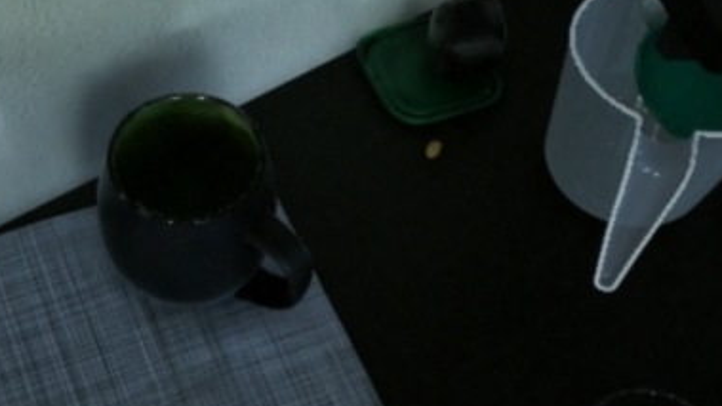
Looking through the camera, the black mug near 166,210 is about 645 mm away.
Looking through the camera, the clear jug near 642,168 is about 595 mm away.
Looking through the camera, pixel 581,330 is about 647 mm away.
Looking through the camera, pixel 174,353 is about 600 mm away.
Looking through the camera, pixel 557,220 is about 692 mm away.
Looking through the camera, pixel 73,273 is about 621 mm away.
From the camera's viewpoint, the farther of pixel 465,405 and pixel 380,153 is pixel 380,153.
